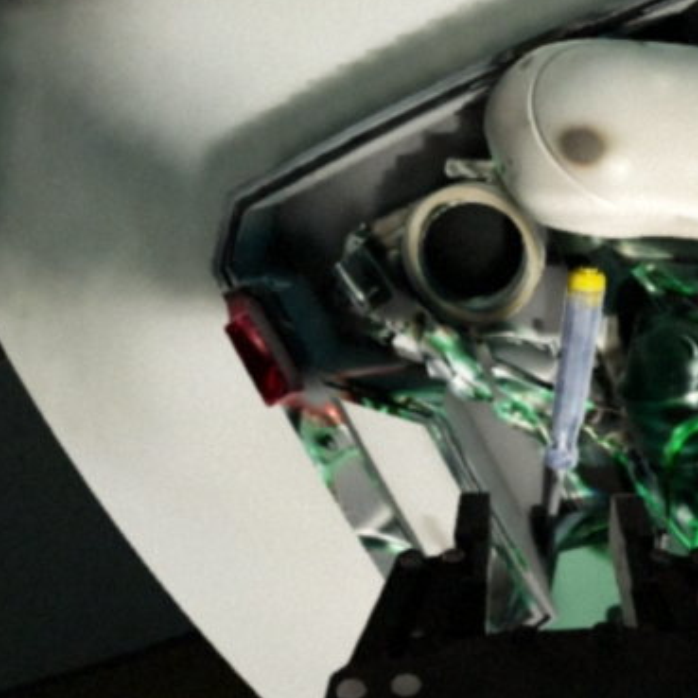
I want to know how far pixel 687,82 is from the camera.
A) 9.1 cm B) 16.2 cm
B)
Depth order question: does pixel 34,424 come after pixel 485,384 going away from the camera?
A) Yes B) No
A)
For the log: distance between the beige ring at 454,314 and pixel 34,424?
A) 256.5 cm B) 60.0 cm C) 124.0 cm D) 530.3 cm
C)
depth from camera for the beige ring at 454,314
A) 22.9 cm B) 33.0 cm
A)
